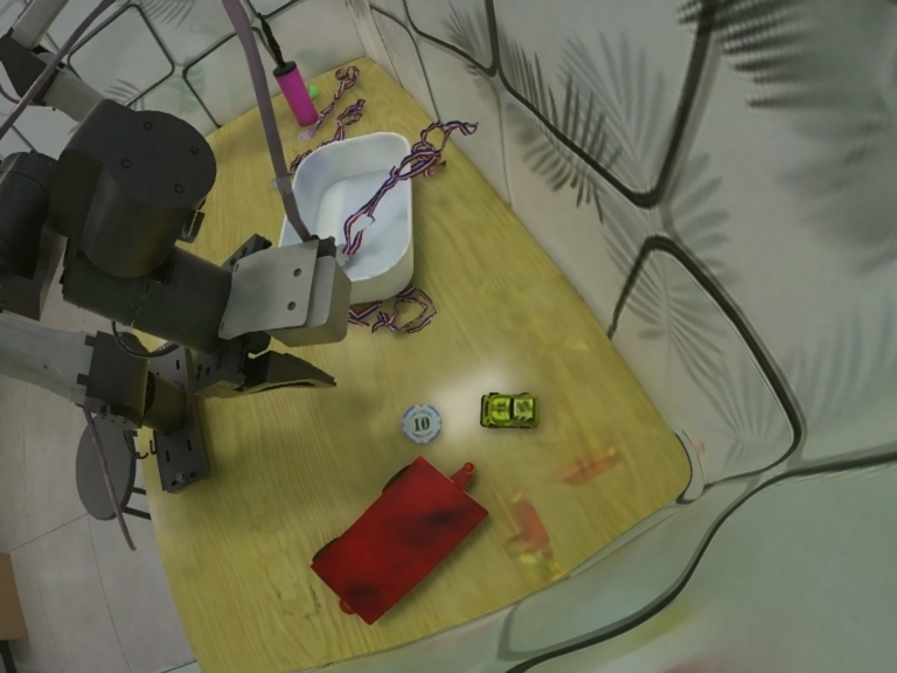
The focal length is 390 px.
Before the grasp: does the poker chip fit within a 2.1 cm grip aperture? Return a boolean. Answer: false
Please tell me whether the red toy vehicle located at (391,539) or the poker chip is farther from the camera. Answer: the poker chip
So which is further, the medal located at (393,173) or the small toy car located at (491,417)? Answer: the medal
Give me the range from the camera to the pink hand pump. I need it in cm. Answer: 51.8 cm
